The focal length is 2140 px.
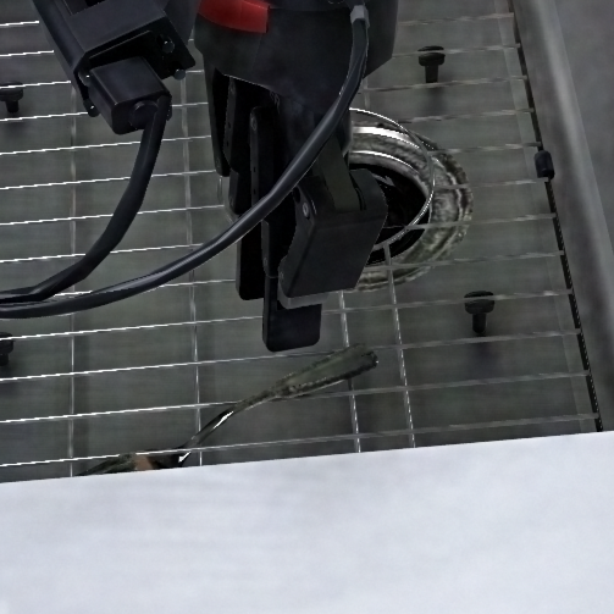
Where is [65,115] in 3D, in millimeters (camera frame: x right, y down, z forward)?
(-133, -106, 1181)

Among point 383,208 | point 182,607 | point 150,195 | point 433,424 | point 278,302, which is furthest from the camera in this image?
point 150,195

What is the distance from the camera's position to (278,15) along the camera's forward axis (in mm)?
721

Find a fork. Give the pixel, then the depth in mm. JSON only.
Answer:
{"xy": [331, 364], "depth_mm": 1041}

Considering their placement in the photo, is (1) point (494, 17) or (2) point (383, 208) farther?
(1) point (494, 17)

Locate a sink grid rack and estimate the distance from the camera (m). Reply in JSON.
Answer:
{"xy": [427, 56], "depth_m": 1.199}

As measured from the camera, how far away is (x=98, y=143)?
3.923ft

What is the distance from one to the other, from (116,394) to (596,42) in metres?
0.301

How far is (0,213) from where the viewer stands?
3.801 ft

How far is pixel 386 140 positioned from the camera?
1195 mm

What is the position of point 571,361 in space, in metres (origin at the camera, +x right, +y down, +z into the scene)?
(0.132, 0.027, 1.070)

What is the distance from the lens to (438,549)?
69.9 cm

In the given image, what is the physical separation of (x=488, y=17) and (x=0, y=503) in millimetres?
588

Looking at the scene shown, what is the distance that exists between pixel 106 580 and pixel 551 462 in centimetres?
15.3

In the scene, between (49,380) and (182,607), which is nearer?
(182,607)

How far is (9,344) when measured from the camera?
1.069 meters

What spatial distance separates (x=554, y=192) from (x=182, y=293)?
0.208m

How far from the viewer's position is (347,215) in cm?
73.8

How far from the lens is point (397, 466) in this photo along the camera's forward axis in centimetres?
72.3
